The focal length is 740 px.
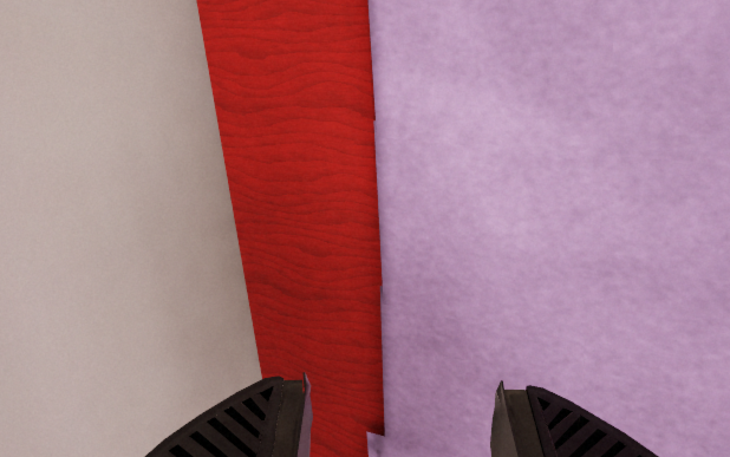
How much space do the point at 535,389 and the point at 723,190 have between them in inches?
4.36

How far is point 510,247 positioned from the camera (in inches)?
9.99

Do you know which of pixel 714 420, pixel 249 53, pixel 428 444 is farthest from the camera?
pixel 428 444

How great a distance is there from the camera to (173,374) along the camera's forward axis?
15.85 inches

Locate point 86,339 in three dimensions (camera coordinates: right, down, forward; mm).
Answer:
(-132, 53, 351)

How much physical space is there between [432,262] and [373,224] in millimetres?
28

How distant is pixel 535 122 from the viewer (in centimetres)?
23.3

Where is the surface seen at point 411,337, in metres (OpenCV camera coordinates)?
(0.018, 0.043, 0.288)

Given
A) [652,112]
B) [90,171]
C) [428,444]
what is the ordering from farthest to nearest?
[90,171], [428,444], [652,112]

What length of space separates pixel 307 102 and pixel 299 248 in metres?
0.063

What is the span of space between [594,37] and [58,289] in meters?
0.254

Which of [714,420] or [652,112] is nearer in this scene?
[652,112]

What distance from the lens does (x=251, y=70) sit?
28.4 cm

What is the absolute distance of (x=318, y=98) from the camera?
27.4 centimetres

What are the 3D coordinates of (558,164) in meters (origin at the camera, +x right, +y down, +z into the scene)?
(0.062, -0.020, 0.235)

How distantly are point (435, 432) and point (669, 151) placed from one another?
0.481 ft

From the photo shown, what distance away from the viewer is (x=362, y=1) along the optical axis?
0.252 metres

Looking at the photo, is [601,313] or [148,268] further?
[148,268]

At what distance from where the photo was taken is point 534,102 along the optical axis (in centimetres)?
23.1

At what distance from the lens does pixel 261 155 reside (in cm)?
29.7

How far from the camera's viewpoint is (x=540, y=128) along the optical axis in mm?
233

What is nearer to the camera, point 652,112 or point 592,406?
point 652,112

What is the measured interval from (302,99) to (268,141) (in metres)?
0.025
